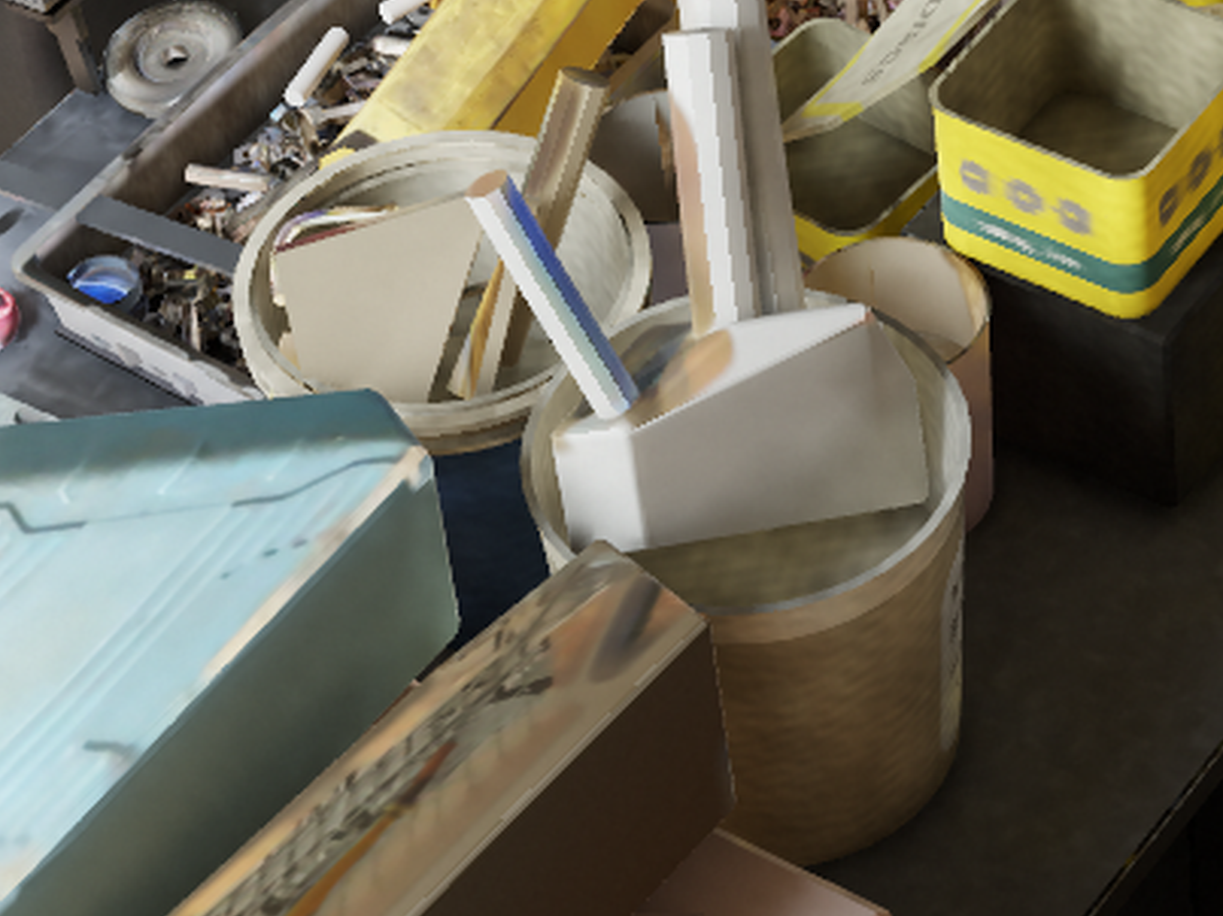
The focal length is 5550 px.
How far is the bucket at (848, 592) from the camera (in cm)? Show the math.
Real size ≈ 20.1 cm
Opposite edges: (522, 482), (900, 321)
Apparent size = √((900 - 522)² + (482 - 321)²) = 411 px
Distance = focal length · real size / apparent size = 5550 · 20.1 / 411 = 271.4 cm
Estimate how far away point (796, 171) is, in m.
3.005
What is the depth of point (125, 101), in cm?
311.4
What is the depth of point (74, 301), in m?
2.942
